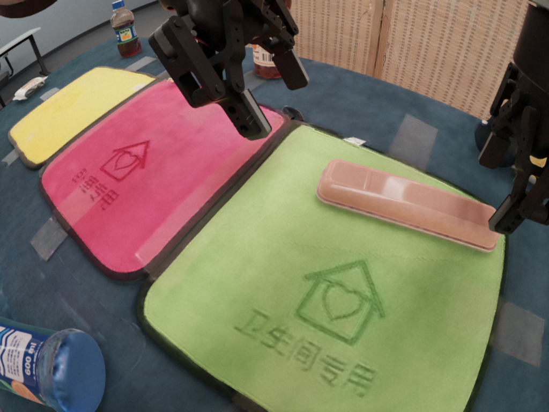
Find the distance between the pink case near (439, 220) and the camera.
0.233 m

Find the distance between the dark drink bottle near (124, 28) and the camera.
0.532 m

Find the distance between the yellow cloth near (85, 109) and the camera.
0.432 m

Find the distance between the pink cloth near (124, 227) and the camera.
0.265 m

